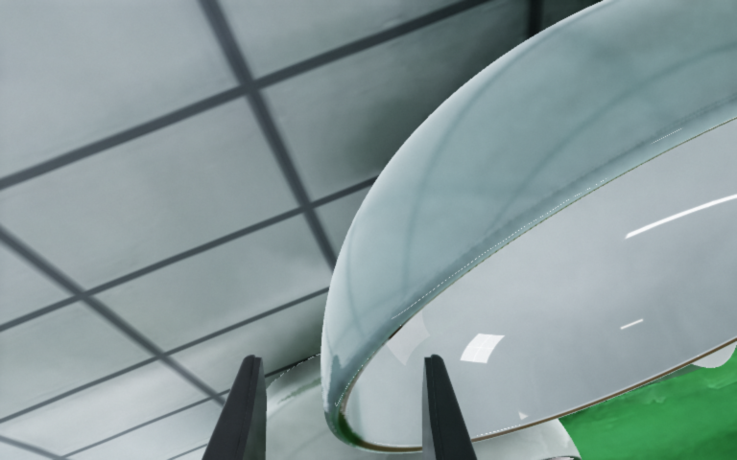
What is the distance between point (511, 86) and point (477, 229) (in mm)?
21

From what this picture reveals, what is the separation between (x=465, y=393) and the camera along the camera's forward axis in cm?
17.7

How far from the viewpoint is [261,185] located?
140 millimetres

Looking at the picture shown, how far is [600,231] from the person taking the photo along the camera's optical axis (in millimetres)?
182

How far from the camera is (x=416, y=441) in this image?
16.1cm

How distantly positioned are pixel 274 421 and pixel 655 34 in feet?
0.462

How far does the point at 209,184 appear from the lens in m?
0.134

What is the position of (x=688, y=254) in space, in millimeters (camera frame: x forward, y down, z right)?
(185, 6, 77)

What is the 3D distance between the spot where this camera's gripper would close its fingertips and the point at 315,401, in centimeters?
6.2

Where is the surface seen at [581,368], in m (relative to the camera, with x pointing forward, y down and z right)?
(0.189, 0.034, 0.052)

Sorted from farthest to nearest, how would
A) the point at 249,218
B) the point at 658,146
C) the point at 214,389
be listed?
the point at 214,389, the point at 249,218, the point at 658,146

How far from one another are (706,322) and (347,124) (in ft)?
0.354

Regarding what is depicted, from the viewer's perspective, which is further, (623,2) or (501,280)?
(501,280)

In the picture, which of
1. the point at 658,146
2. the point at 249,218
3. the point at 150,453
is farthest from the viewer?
the point at 150,453

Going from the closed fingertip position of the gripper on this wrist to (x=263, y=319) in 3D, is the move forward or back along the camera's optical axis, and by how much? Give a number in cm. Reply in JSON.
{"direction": "forward", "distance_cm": 5.3}

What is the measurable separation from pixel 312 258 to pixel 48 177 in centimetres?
6.5

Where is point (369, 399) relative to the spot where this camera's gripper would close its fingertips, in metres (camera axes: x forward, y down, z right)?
(0.014, 0.007, 0.005)

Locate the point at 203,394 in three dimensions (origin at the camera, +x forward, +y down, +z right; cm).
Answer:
(21.6, 4.6, -4.6)

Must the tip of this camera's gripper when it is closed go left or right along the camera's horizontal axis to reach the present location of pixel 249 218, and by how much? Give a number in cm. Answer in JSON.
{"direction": "left", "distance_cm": 1.9}

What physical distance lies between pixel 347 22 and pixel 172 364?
0.367 feet

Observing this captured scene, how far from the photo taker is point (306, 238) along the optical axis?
0.162m

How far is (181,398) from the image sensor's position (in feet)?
0.696

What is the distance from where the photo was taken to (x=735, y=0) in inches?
3.51

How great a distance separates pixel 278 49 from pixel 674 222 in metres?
0.113

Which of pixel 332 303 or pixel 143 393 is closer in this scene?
pixel 332 303

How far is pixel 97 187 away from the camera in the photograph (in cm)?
12.4
